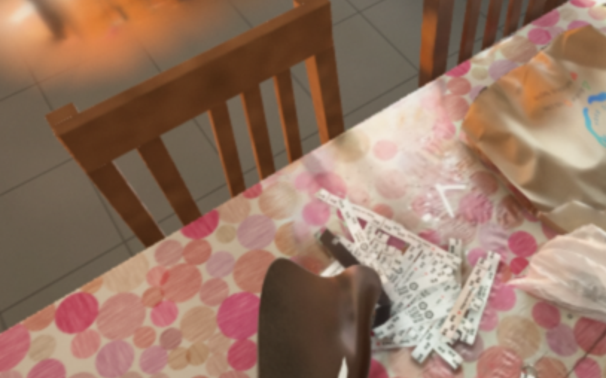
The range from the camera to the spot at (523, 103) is 38 inches.
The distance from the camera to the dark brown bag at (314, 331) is 25 inches.
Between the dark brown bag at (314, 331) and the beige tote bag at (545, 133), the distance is 22 inches.
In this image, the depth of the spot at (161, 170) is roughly 36 inches.
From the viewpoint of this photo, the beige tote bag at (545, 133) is 37 inches away.
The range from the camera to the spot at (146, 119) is 32 inches.
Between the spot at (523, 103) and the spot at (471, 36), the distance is 9 inches.
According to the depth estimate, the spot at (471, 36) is 45 inches from the camera.
